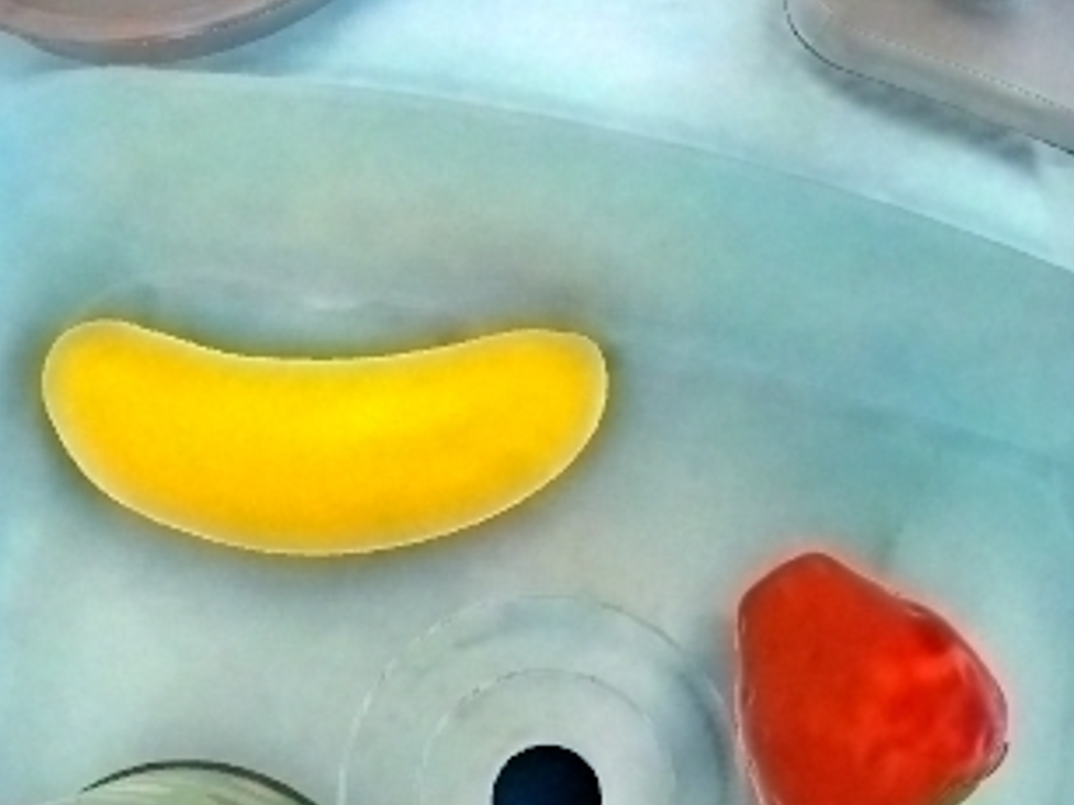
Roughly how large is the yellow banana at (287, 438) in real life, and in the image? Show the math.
Real size ~ 7.7 cm
Edges: (60, 435), (587, 444)
Size in the image = sqrt((587 - 60)**2 + (444 - 435)**2) = 527 px
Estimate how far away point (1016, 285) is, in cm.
10.5
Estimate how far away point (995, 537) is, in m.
0.153
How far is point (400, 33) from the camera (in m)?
0.101
